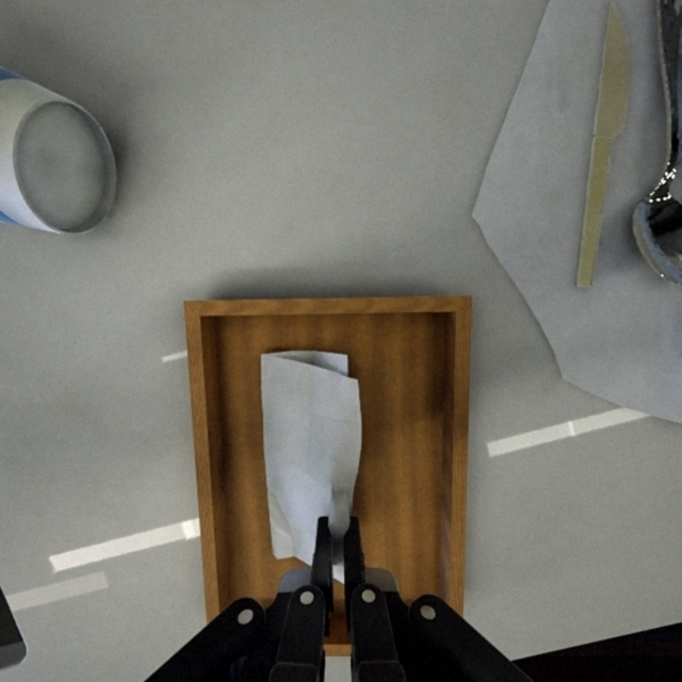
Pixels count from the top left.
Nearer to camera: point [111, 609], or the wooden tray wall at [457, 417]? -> the wooden tray wall at [457, 417]
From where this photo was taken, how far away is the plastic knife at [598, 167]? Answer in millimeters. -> roughly 162 mm
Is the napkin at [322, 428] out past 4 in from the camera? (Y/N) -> Y
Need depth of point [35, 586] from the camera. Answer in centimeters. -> roughly 19.8 cm
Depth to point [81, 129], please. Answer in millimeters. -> roughly 145 mm
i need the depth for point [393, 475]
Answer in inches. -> roughly 7.0 in
